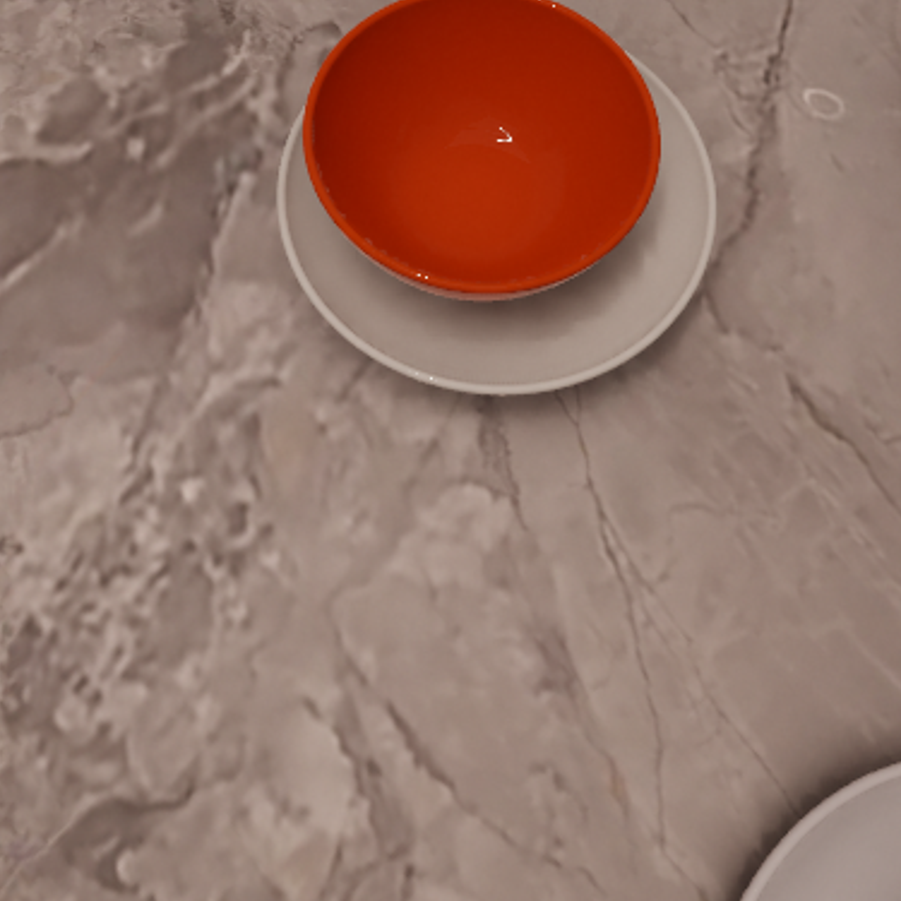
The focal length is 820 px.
* **estimated width of the orange bowl at (469, 138):** 0.11 m
* **measured depth of the orange bowl at (469, 138):** 0.31 m
